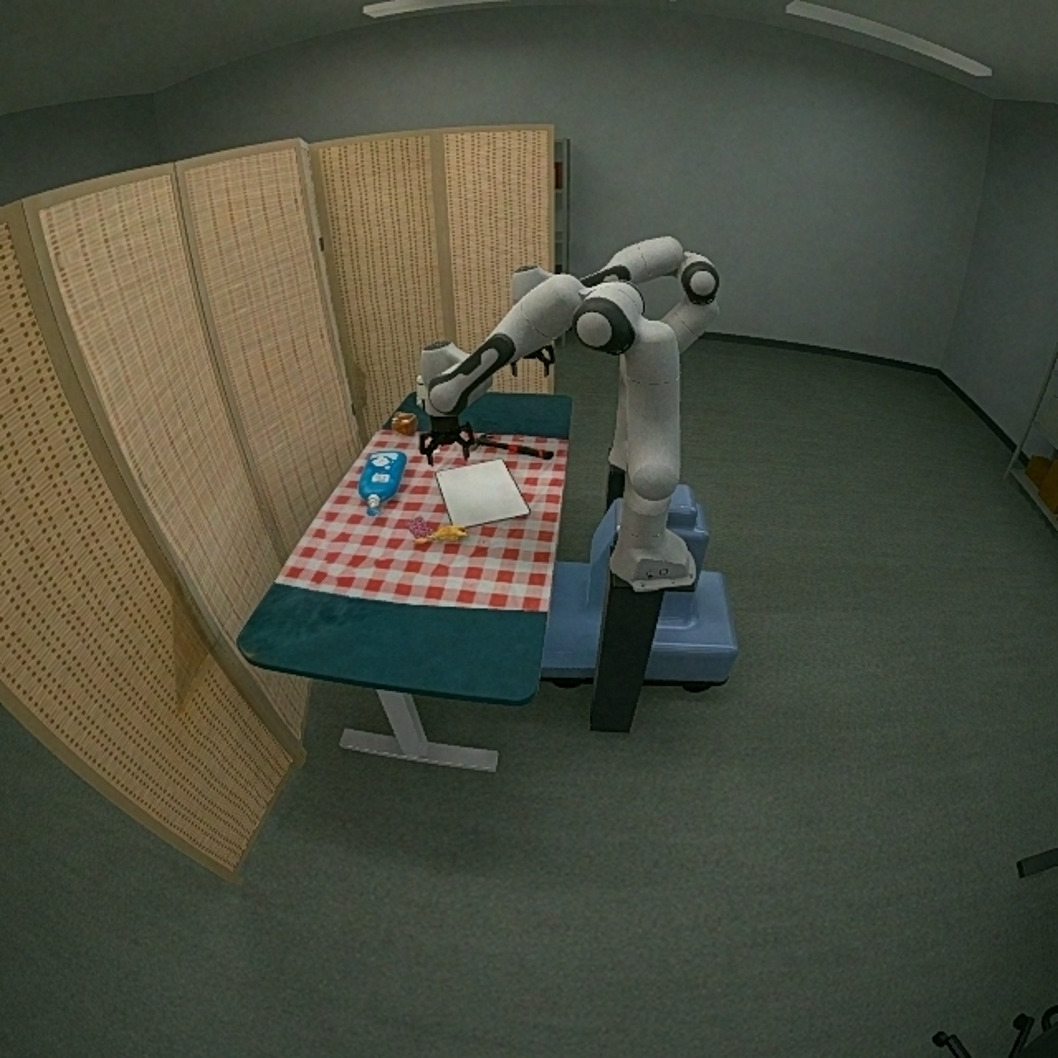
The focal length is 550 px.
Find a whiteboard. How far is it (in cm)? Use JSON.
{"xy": [473, 496], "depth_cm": 161.1}
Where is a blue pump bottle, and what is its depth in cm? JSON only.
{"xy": [392, 463], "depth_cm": 165.7}
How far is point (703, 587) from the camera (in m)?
1.91
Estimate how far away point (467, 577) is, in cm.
135.7
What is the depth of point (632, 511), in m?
1.22
